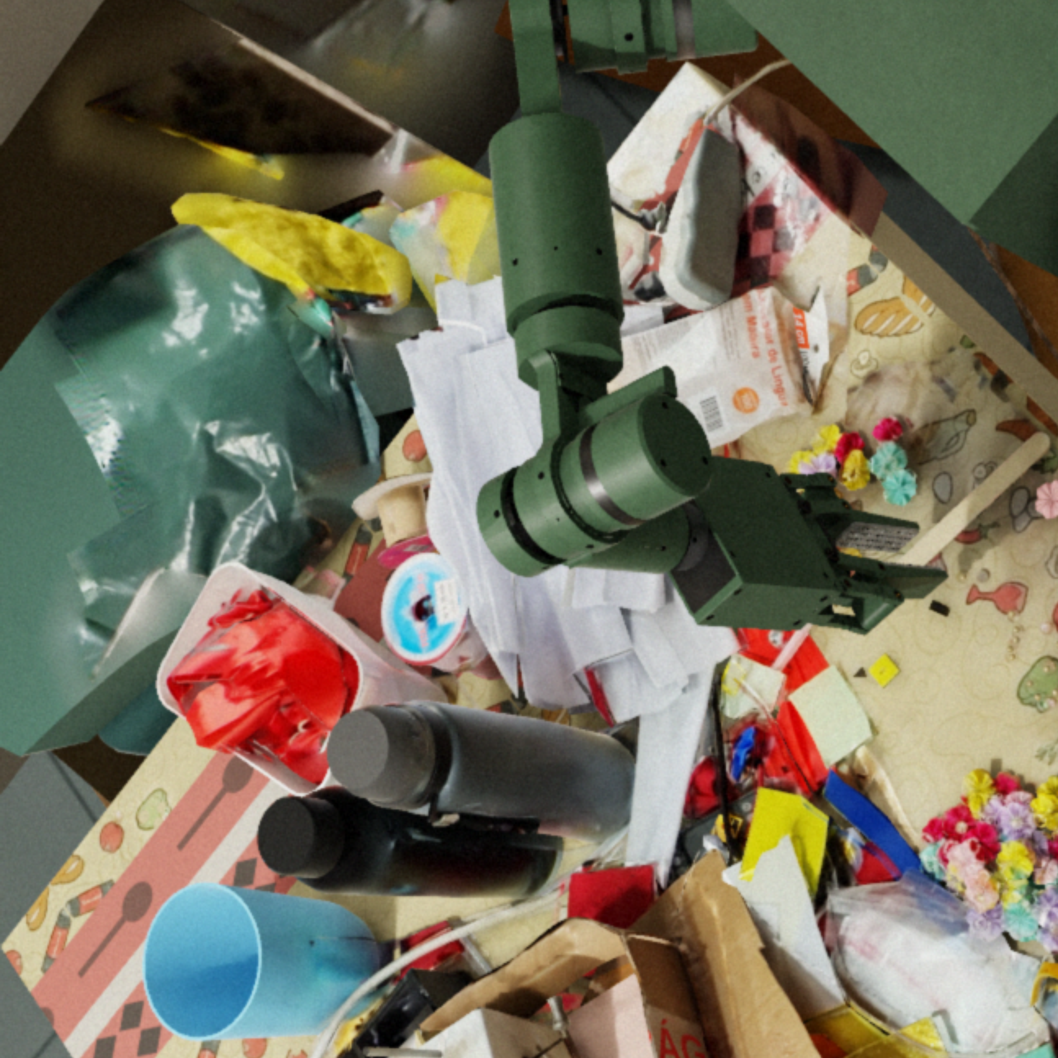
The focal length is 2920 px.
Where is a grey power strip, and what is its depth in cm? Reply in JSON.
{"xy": [707, 277], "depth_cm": 189.6}
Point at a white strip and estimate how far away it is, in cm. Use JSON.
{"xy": [656, 828], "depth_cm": 187.0}
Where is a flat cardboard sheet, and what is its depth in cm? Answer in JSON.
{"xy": [741, 1008], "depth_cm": 176.9}
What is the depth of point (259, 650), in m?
1.954
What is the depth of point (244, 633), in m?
1.970
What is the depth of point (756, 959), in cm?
176.9
